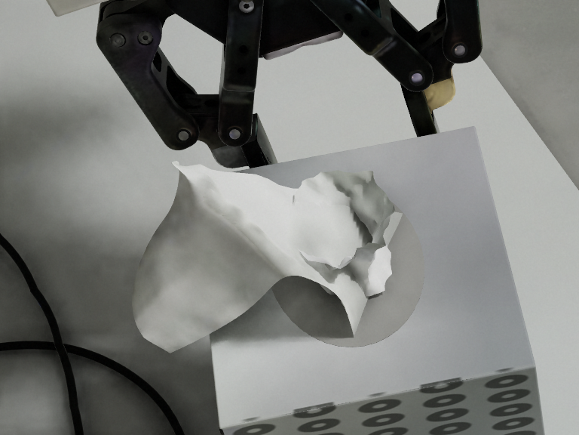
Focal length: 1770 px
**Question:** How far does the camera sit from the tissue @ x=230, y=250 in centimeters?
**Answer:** Roughly 59.5 cm.

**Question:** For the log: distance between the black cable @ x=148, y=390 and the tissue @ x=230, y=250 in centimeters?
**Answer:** Roughly 18.6 cm.

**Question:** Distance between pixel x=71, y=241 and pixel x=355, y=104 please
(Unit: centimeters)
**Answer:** Roughly 15.2 cm.

